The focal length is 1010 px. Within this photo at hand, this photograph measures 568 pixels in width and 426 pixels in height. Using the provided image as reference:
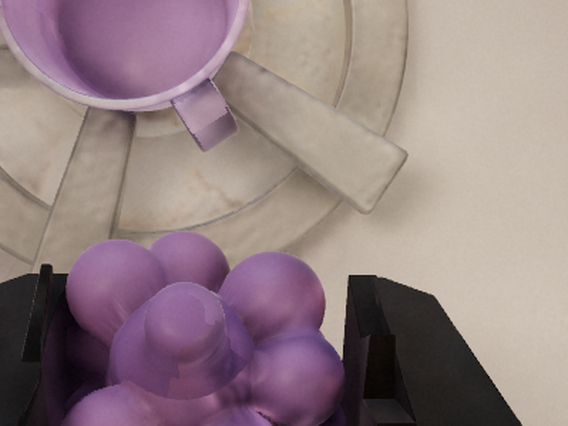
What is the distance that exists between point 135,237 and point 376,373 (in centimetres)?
13.5

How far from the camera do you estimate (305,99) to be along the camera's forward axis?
234mm

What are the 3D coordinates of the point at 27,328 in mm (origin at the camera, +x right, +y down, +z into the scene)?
(-31, 14, 122)

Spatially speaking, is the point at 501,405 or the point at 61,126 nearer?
the point at 501,405

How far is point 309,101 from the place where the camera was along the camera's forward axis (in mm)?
234

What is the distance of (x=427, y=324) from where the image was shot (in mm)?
127

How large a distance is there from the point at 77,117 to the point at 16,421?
6.05 inches

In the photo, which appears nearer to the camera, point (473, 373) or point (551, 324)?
point (473, 373)

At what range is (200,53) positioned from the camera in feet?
0.799

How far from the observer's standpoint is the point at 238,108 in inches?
9.23

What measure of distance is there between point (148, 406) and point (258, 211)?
0.132m

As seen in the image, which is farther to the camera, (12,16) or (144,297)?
(12,16)

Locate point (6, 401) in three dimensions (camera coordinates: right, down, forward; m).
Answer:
(-0.031, 0.021, 0.111)

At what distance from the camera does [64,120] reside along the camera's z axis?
25.3cm

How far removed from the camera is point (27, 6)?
0.707 feet

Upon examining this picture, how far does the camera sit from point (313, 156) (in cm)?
23.4

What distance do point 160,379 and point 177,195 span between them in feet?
0.467
